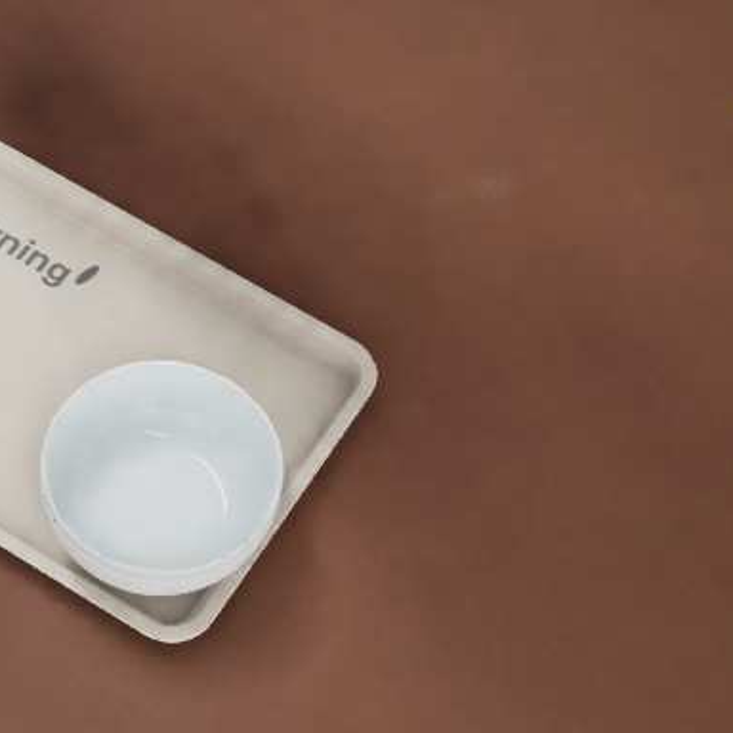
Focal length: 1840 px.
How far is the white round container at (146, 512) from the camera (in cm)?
92.0
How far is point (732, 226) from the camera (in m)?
1.11
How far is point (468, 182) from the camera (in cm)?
110.5
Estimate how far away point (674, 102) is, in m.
1.16
